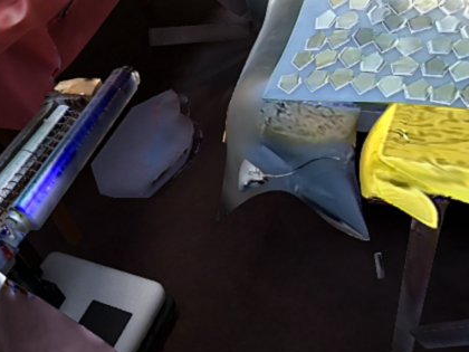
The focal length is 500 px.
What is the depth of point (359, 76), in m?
0.888
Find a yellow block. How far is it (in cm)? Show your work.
Pixel: (407, 172)
Edge pixels: (441, 107), (441, 225)
Apparent span = 225 - 107 = 118 px
Physical span ≈ 19.1 cm
Depth = focal length * physical span / apparent span = 500 * 19.1 / 118 = 80.9 cm
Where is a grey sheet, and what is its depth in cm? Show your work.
Pixel: (260, 141)
Edge pixels: (228, 108), (357, 122)
Apparent span = sqrt((357 - 228)^2 + (122 - 108)^2) = 130 px
Physical span ≈ 25.7 cm
Depth = focal length * physical span / apparent span = 500 * 25.7 / 130 = 98.8 cm
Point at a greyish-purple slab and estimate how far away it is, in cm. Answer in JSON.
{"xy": [133, 145], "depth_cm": 201.9}
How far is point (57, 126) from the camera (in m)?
0.734
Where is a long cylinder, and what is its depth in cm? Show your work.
Pixel: (30, 216)
Edge pixels: (54, 149), (81, 169)
Apparent span = sqrt((81 - 54)^2 + (169 - 149)^2) = 34 px
Physical span ≈ 3.7 cm
Depth = focal length * physical span / apparent span = 500 * 3.7 / 34 = 54.4 cm
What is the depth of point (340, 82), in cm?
89.3
